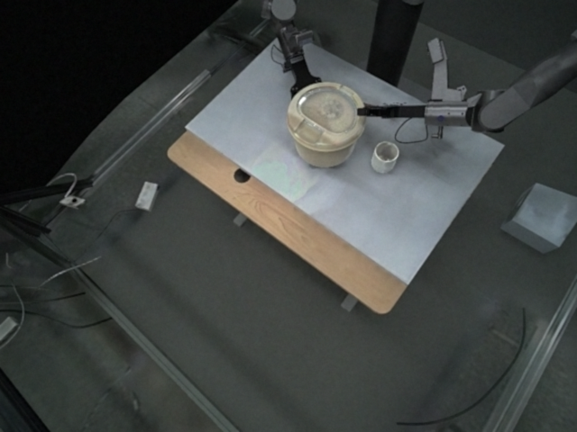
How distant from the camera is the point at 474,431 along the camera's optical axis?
1.26 metres

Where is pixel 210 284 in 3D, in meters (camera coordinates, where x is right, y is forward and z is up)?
(-0.353, 1.536, -0.312)

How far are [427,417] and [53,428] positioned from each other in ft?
4.82

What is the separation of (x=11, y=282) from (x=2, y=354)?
1.052 feet

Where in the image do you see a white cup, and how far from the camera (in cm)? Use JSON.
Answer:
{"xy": [383, 152], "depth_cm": 95.9}

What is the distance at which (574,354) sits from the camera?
4.394ft

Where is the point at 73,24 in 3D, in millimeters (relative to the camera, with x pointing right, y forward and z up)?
(-940, 1485, 837)

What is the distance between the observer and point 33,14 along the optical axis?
1331mm

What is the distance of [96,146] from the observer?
1.87 metres

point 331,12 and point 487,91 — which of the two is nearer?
point 487,91

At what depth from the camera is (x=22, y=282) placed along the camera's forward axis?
159.7cm

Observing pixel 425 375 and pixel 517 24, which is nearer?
pixel 425 375

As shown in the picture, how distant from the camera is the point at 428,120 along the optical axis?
0.73 m

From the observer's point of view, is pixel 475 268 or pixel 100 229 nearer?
pixel 475 268

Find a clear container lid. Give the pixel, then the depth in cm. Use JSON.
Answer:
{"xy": [332, 104], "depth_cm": 86.8}

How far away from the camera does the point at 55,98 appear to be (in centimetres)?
160.2

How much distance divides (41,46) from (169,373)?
4.790 ft

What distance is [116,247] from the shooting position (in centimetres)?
163.5

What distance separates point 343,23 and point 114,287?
6.495 ft
